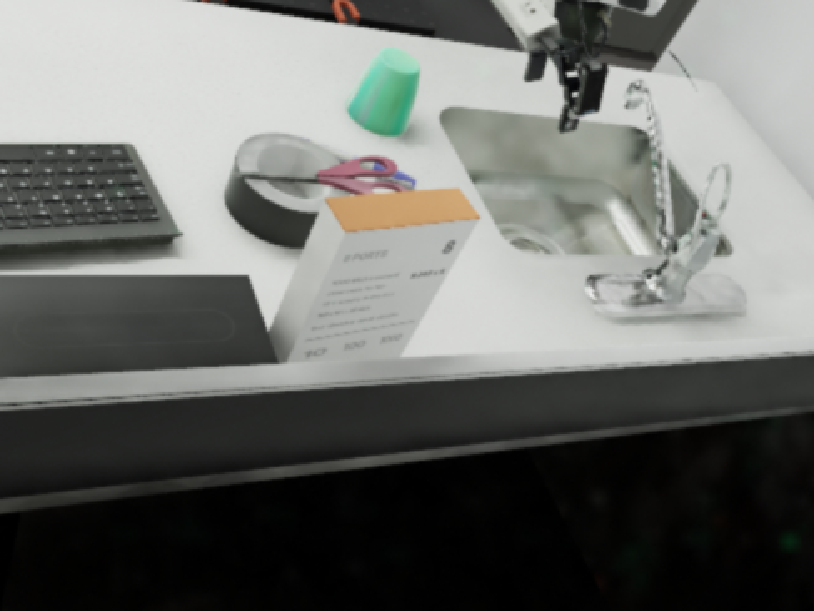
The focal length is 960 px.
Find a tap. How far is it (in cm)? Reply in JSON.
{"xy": [703, 232], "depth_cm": 105.1}
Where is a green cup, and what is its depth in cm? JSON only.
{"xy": [382, 84], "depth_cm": 108.1}
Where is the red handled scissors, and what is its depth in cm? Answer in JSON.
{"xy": [347, 172], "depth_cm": 95.1}
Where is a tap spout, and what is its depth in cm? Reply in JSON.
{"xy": [633, 95], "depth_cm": 116.9}
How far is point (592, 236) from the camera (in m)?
1.42
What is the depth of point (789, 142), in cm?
151.3
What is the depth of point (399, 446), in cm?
80.3
